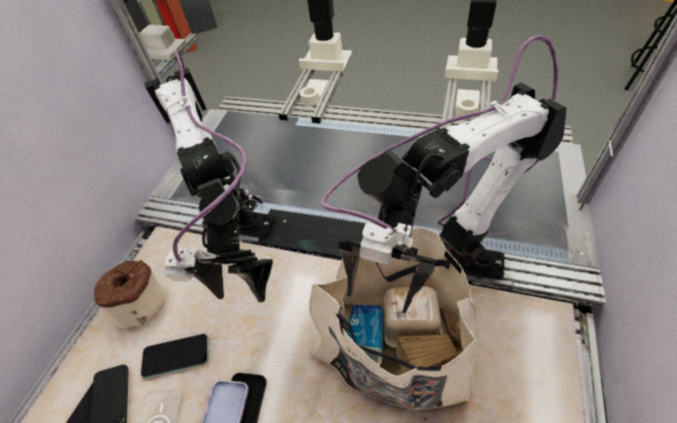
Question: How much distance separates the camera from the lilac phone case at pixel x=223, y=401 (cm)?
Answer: 81.6 cm.

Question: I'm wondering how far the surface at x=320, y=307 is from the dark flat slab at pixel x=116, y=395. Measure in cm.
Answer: 50.4 cm.

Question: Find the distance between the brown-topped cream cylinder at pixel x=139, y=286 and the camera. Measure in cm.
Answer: 89.9 cm.

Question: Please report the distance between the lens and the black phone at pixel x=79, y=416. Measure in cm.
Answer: 82.6 cm.

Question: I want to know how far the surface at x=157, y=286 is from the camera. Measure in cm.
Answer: 96.3 cm.

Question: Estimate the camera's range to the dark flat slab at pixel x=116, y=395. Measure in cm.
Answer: 84.3 cm.

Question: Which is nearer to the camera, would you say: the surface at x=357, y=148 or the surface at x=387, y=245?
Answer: The surface at x=387, y=245.

